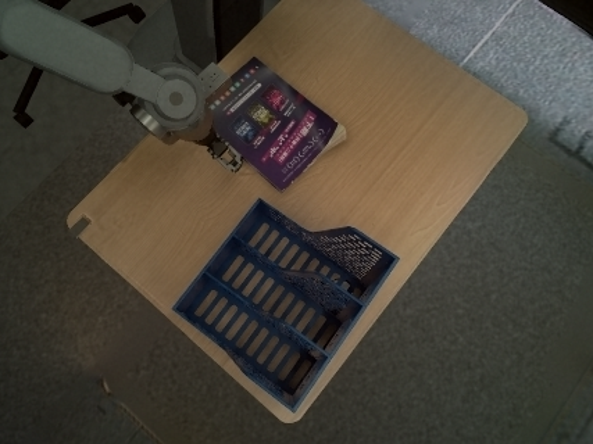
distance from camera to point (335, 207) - 100.4 cm
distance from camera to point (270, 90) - 106.1 cm
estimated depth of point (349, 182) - 101.9 cm
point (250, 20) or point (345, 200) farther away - Point (250, 20)
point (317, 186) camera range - 101.5 cm
